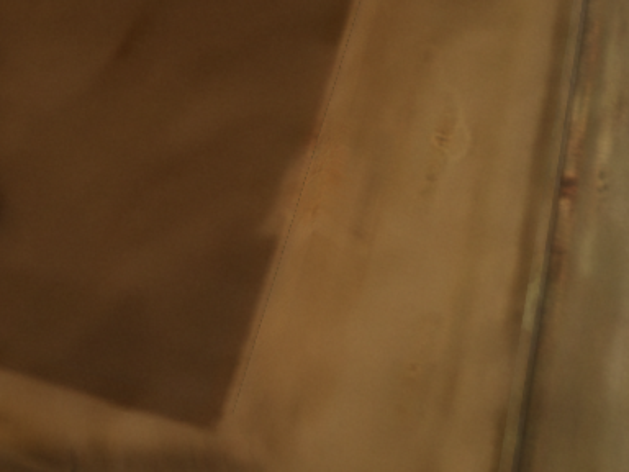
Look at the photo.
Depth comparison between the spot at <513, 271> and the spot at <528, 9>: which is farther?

The spot at <528, 9>.

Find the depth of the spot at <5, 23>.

35.1 centimetres.

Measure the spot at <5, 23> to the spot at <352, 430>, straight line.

25.2 centimetres.

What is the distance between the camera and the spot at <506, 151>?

30.7 centimetres.

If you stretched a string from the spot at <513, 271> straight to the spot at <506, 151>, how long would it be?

5.3 centimetres.

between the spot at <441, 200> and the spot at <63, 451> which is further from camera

The spot at <441, 200>.

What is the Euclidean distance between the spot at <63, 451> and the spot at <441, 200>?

17.1 centimetres.

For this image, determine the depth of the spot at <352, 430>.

26.0 centimetres.

